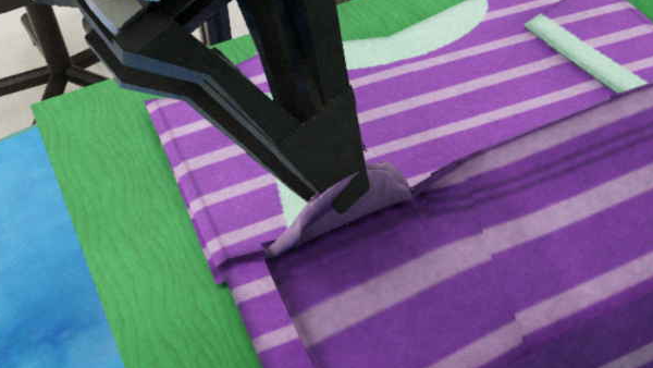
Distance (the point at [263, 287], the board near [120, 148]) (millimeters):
123
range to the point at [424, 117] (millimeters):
364
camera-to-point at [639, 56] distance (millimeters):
390
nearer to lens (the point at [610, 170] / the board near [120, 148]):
point at [610, 170]
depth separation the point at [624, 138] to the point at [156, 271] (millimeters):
61
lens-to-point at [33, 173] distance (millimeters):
457
